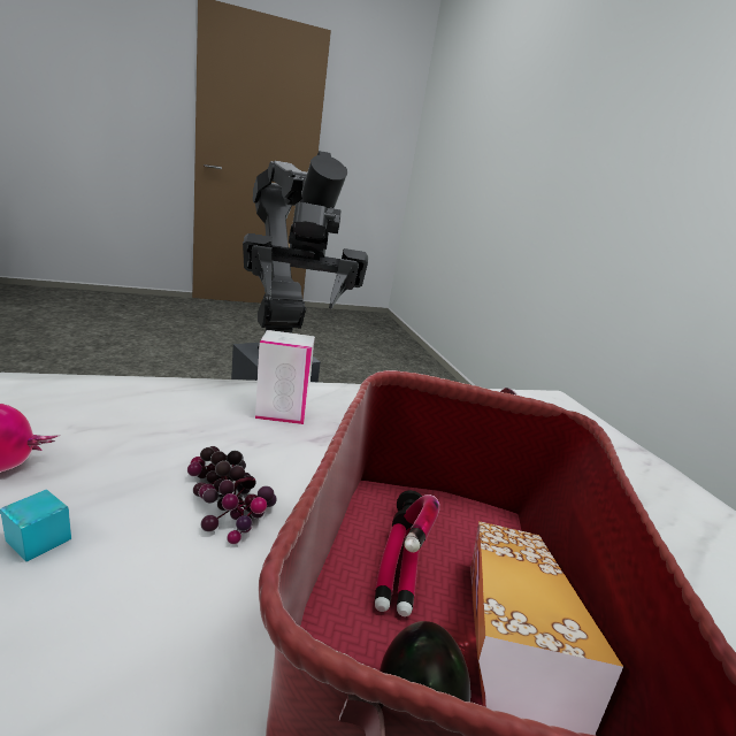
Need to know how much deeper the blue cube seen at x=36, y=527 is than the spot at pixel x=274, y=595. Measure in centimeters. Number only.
18.7

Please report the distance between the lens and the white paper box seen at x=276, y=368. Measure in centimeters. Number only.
71.5

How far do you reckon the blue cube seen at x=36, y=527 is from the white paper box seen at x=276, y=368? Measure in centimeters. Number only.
35.7

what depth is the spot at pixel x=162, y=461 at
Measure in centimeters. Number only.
60.8

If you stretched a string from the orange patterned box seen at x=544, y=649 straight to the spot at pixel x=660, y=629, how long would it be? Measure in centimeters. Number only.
7.5

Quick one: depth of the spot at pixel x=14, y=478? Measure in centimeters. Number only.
53.7

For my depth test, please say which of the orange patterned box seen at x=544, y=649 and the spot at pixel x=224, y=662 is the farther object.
spot at pixel x=224, y=662

